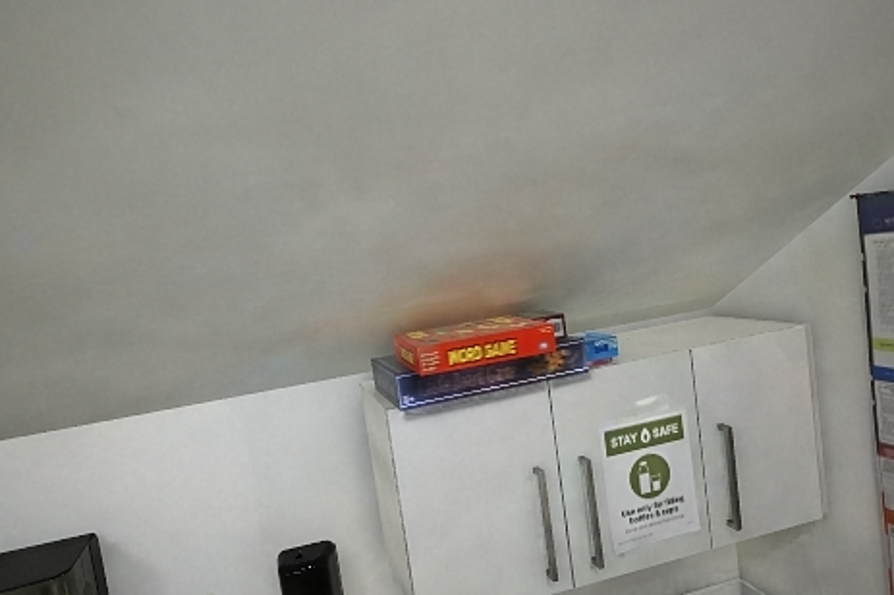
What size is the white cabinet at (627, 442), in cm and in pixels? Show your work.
Physical size ≈ 46.0 cm
Edges: (618, 361), (643, 567)
Size in pixels = √((643 − 618)² + (567 − 361)²) = 208 px
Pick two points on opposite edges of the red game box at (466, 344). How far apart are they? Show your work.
Physical size ≈ 31.9 cm
Edges: (397, 357), (553, 329)
Size in pixels = √((553 − 397)² + (357 − 329)²) = 158 px
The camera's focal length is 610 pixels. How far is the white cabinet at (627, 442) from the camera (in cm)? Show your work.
Distance from the camera = focal length × physical size / size in pixels = 610 × 46.0 / 208 = 134.9 cm
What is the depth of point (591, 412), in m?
1.27
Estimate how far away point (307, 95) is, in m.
0.69
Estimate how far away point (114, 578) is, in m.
1.39
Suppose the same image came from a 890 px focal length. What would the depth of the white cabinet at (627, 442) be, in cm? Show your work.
Distance from the camera = focal length × physical size / size in pixels = 890 × 46.0 / 208 = 196.8 cm
